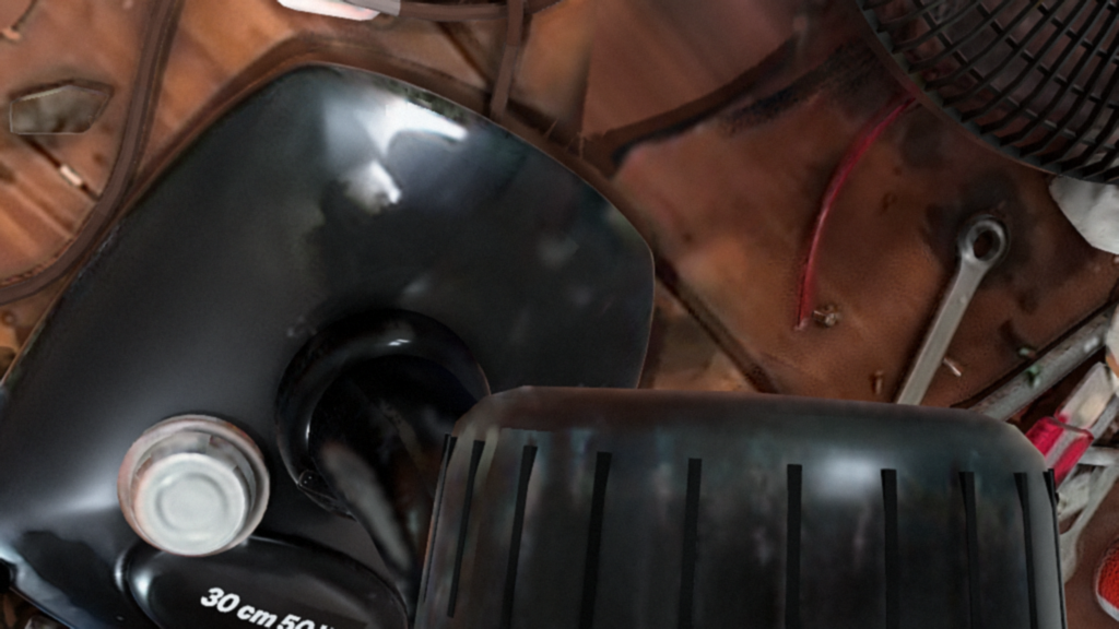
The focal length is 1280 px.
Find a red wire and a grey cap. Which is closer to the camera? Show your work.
Red wire: pixel (824, 210), depth ≈ 51.6 cm
Grey cap: pixel (222, 481), depth ≈ 41.5 cm
Depths: 41.5 < 51.6
Closer: grey cap
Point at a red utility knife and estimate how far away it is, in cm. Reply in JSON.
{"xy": [1082, 406], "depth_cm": 56.0}
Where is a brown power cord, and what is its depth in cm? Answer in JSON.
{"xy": [120, 171], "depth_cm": 42.6}
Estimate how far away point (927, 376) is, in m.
0.55
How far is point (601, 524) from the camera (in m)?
0.16
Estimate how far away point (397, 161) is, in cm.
43.1
